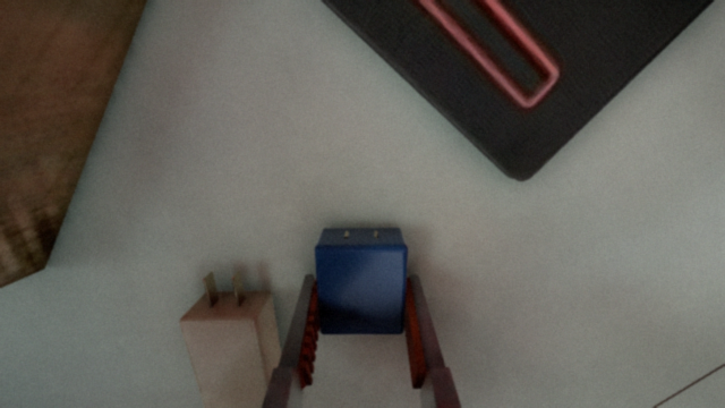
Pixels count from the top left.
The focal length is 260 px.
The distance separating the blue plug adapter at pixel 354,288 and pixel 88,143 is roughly 4.9 inches.
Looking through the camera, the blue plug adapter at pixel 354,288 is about 4.1 inches away.
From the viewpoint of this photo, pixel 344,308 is 4.2 inches away.
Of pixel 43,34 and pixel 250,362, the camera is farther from pixel 250,362.
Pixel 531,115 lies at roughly 3.9 inches from the camera.
